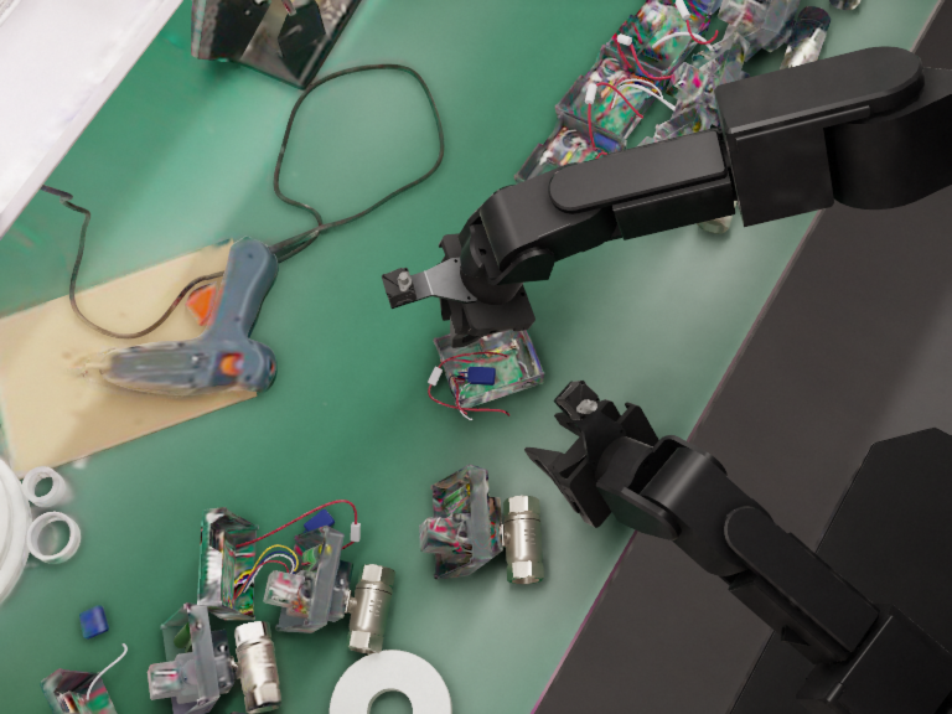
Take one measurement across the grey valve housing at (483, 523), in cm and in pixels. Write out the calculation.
Actual span ≈ 11.3 cm
Edges: (425, 520), (540, 526)
Apparent span = √((540 − 425)² + (526 − 520)²) = 115 px
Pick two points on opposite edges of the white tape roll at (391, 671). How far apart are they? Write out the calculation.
Actual span ≈ 10.0 cm
Edges: (337, 681), (445, 681)
Apparent span = 445 − 337 = 108 px
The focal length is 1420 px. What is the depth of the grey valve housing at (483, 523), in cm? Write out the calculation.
Depth = focal length × actual span / apparent span = 1420 × 11.3 / 115 = 139.5 cm
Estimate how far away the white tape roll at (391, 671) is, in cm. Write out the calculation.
Depth = focal length × actual span / apparent span = 1420 × 10.0 / 108 = 131.5 cm
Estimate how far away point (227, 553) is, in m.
1.355
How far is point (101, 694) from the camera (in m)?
1.342
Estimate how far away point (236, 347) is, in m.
1.424
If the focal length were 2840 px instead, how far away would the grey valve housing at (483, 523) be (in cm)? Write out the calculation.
Depth = focal length × actual span / apparent span = 2840 × 11.3 / 115 = 279.1 cm
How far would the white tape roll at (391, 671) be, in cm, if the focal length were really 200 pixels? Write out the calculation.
Depth = focal length × actual span / apparent span = 200 × 10.0 / 108 = 18.5 cm
